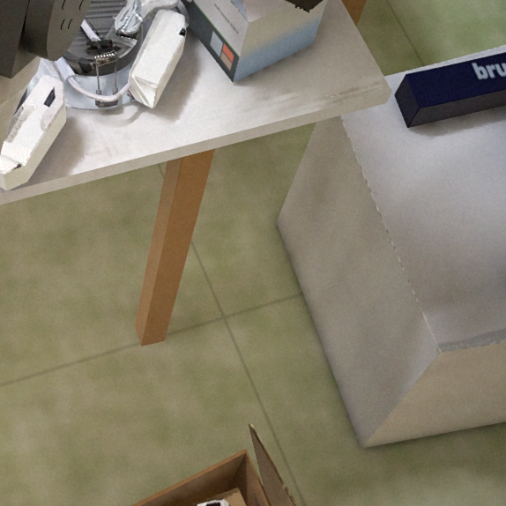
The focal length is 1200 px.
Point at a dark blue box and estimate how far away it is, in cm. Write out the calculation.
Pixel: (441, 100)
Endpoints: (463, 61), (474, 112)
Apparent span = √((474 - 463)² + (112 - 61)²) = 52 px
Physical span ≈ 5.6 cm
Distance = focal length × physical span / apparent span = 1200 × 5.6 / 52 = 129.2 cm
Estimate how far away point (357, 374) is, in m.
1.344
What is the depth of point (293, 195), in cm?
142.8
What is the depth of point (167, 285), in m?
1.285
